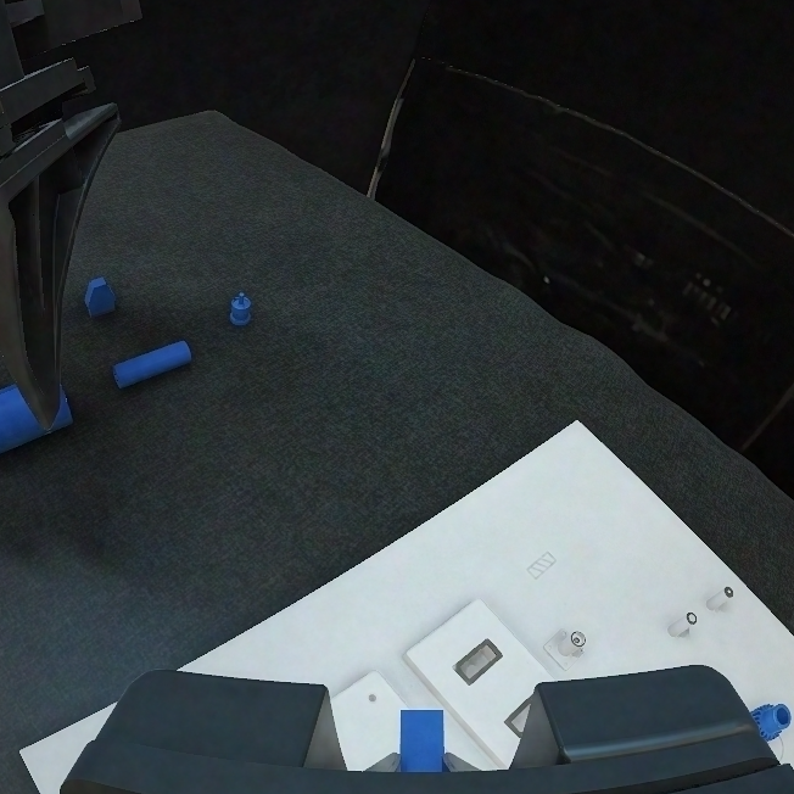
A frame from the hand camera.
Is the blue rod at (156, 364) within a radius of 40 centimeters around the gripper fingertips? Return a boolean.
true

